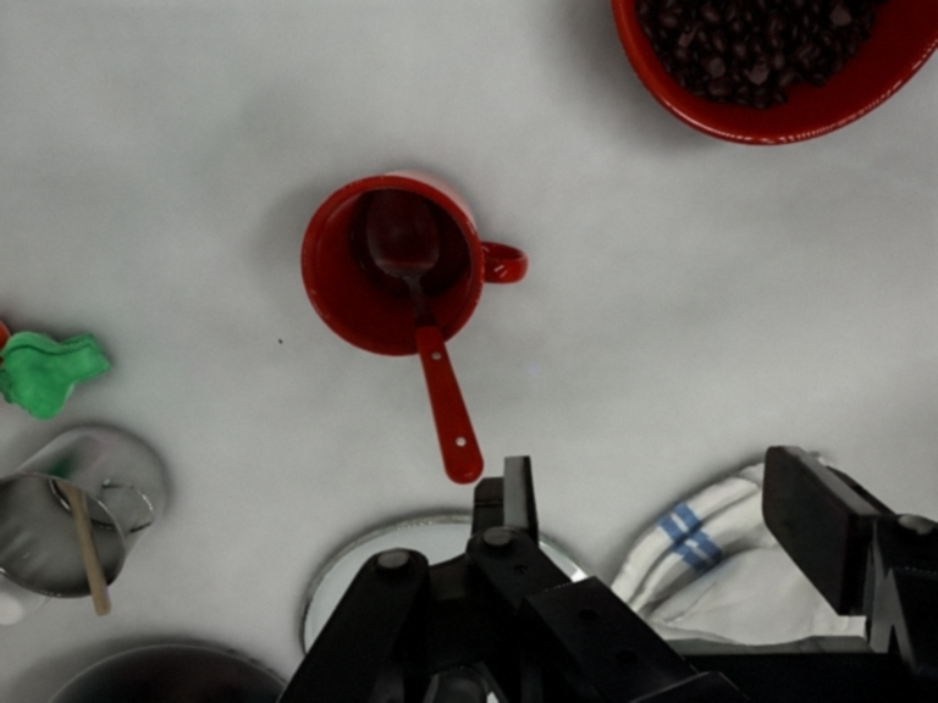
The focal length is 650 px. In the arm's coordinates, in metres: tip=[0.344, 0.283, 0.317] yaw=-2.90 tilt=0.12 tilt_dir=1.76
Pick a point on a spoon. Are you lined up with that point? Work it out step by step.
Spoon: pixel (389, 237)
Where the gripper would land: (555, 254)
Gap right in the picture ≈ -0.098 m
Gap up in the picture ≈ 0.021 m
Picture right, in the arm's axes = (cos(yaw), sin(yaw)) = (cos(-2.90), sin(-2.90)) = (-0.971, -0.239)
Picture up, in the arm's axes = (-sin(yaw), cos(yaw)) = (0.239, -0.971)
Move = gap right × picture right + gap up × picture up = -0.098 × (-0.971, -0.239) + 0.021 × (0.239, -0.971) = (0.100, 0.003) m
Goal = tip + move = (0.344, 0.283) + (0.100, 0.003) = (0.444, 0.286) m
Length of the move = √(0.100² + 0.003²) = 0.100 m
Lined up (within 0.02 m)? 0.100 ≥ 0.02, so no
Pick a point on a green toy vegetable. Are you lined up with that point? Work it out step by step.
Green toy vegetable: pixel (36, 364)
Where the gripper would land: (555, 254)
Gap right in the picture ≈ -0.321 m
Gap up in the picture ≈ -0.042 m
Picture right, in the arm's axes = (cos(yaw), sin(yaw)) = (cos(-2.90), sin(-2.90)) = (-0.971, -0.239)
Picture up, in the arm's axes = (-sin(yaw), cos(yaw)) = (0.239, -0.971)
Move = gap right × picture right + gap up × picture up = -0.321 × (-0.971, -0.239) + (-0.042) × (0.239, -0.971) = (0.302, 0.118) m
Goal = tip + move = (0.344, 0.283) + (0.302, 0.118) = (0.646, 0.401) m
Length of the move = √(0.302² + 0.118²) = 0.324 m
Lined up (within 0.02 m)? 0.324 ≥ 0.02, so no
